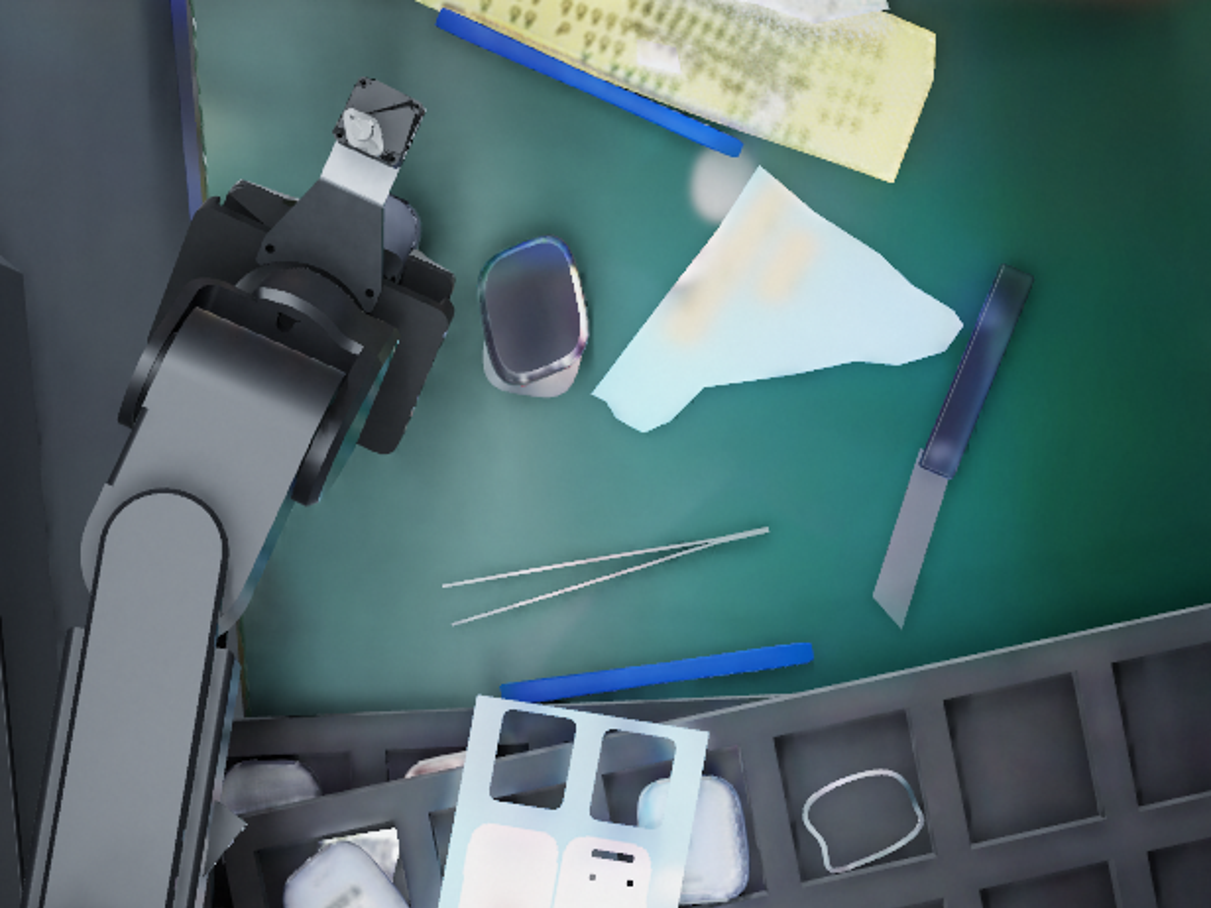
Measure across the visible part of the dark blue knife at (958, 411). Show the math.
Real size ≈ 15.2 cm
Endpoints: (884, 608), (1014, 267)
Size in pixels = sqrt((1014 - 884)^2 + (608 - 267)^2) = 365 px
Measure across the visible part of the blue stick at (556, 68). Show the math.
Real size ≈ 13.6 cm
Endpoints: (438, 16), (741, 151)
Size in pixels = sqrt((741 - 438)^2 + (151 - 16)^2) = 332 px
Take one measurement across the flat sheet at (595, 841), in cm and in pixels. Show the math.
Real size ≈ 9.4 cm
Endpoints: (454, 816), (685, 858)
Size in pixels = sqrt((685 - 454)^2 + (858 - 816)^2) = 235 px
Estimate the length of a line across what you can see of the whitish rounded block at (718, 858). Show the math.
Real size ≈ 4.7 cm
Endpoints: (711, 901), (732, 786)
Size in pixels = sqrt((732 - 711)^2 + (901 - 786)^2) = 117 px
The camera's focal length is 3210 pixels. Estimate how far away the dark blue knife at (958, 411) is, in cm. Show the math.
Distance from the camera = focal length * real size / size in pixels = 3210 * 15.2 / 365 = 133.7 cm
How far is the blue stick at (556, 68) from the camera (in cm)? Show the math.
Distance from the camera = focal length * real size / size in pixels = 3210 * 13.6 / 332 = 131.5 cm
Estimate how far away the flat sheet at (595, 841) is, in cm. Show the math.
Distance from the camera = focal length * real size / size in pixels = 3210 * 9.4 / 235 = 128.4 cm
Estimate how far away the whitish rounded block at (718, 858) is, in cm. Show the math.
Distance from the camera = focal length * real size / size in pixels = 3210 * 4.7 / 117 = 128.9 cm
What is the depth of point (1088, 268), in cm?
134.0
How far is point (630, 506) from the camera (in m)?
1.325
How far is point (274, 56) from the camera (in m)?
1.317
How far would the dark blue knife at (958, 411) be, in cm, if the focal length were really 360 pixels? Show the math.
Distance from the camera = focal length * real size / size in pixels = 360 * 15.2 / 365 = 15.0 cm
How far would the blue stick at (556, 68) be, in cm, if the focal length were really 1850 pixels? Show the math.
Distance from the camera = focal length * real size / size in pixels = 1850 * 13.6 / 332 = 75.8 cm
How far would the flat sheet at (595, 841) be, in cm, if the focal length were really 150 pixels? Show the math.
Distance from the camera = focal length * real size / size in pixels = 150 * 9.4 / 235 = 6.0 cm
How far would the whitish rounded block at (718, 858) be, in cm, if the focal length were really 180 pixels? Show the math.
Distance from the camera = focal length * real size / size in pixels = 180 * 4.7 / 117 = 7.2 cm
